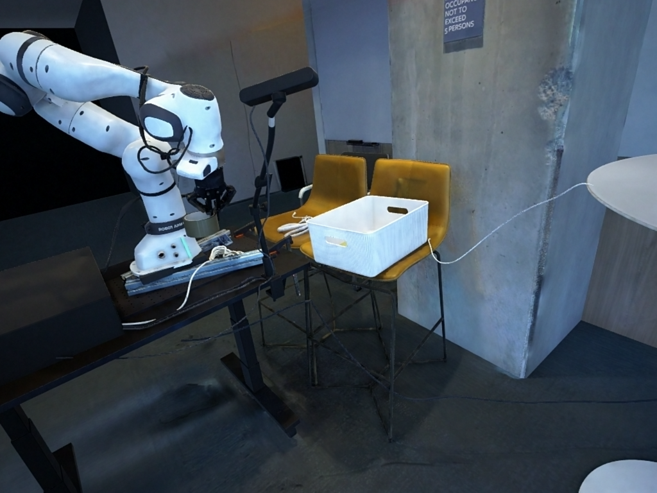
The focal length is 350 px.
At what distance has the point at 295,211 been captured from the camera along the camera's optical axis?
6.145 feet

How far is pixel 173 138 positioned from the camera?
0.797m

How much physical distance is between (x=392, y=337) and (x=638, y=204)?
0.783 meters

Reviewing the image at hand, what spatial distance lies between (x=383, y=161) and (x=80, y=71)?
1.102m

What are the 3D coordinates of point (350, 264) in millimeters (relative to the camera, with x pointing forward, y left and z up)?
(1166, -74, -61)

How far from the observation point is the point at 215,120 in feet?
2.594

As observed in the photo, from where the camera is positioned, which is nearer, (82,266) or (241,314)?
(82,266)

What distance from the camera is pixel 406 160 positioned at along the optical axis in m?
1.492

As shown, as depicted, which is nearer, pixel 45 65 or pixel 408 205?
pixel 45 65

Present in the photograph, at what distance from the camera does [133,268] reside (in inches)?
43.92

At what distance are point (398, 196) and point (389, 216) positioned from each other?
14.0 centimetres

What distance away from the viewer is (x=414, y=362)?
1741 mm

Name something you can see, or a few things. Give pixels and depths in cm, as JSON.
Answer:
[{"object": "white basket", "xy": [342, 220], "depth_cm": 139.3}, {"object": "leather chair", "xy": [438, 187], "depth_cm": 138.6}]

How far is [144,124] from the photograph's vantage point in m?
0.788

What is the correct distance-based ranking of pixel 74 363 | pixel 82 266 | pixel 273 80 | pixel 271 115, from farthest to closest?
pixel 82 266, pixel 74 363, pixel 271 115, pixel 273 80

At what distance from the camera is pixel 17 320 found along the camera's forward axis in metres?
0.810

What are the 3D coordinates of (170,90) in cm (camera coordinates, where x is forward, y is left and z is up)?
(82.6, 37.2, 36.8)

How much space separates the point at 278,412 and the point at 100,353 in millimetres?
782
